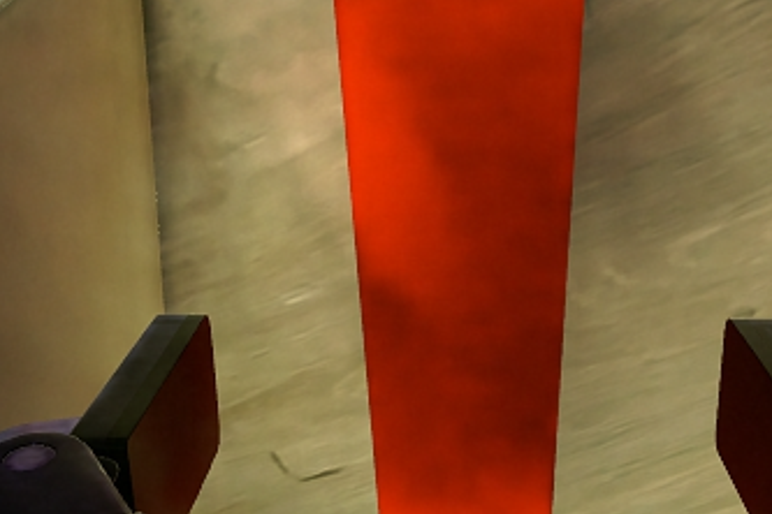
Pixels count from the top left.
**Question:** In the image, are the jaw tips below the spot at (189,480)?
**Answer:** no

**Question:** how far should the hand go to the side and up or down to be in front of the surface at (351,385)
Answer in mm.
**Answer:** left by 53 / down by 163

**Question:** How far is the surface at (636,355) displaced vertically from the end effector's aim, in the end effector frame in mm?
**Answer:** down by 144

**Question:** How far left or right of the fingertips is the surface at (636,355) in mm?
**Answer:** right by 89

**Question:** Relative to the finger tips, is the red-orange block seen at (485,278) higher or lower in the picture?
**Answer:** higher

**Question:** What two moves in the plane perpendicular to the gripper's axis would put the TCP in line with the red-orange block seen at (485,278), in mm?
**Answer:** right by 5 / down by 10

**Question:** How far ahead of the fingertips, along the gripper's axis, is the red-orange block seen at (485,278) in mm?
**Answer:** 62

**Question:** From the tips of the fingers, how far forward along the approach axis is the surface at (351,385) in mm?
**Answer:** 317

